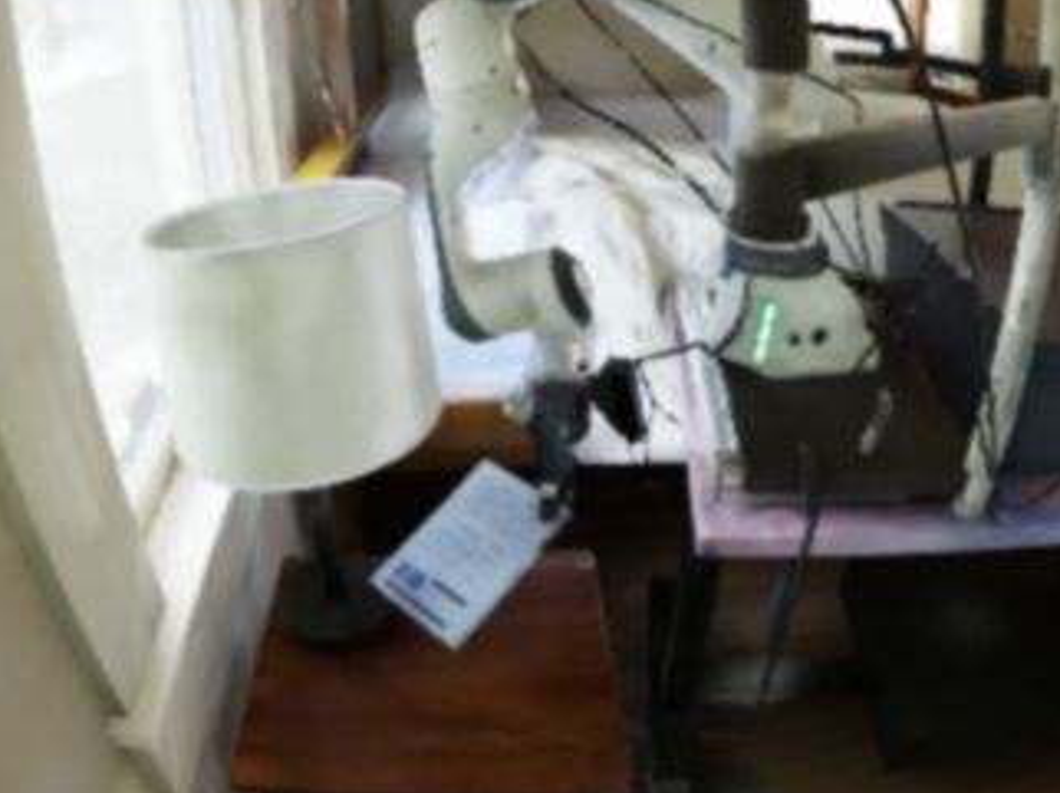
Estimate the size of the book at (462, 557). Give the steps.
True size ~ 19.8 cm
Edges: (411, 616), (529, 483)
Apparent size = sqrt((529 - 411)**2 + (616 - 483)**2) = 178 px
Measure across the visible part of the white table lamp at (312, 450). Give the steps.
True size ~ 53.7 cm
Edges: (267, 187), (347, 654)
Apparent size = sqrt((347 - 267)**2 + (654 - 187)**2) = 474 px
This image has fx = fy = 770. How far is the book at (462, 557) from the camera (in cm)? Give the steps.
Distance = focal length * true size / apparent size = 770 * 19.8 / 178 = 85.7 cm
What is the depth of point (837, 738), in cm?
113.3
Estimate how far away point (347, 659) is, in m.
0.834
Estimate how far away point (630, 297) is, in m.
1.149
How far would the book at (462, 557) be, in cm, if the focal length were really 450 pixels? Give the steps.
Distance = focal length * true size / apparent size = 450 * 19.8 / 178 = 50.1 cm
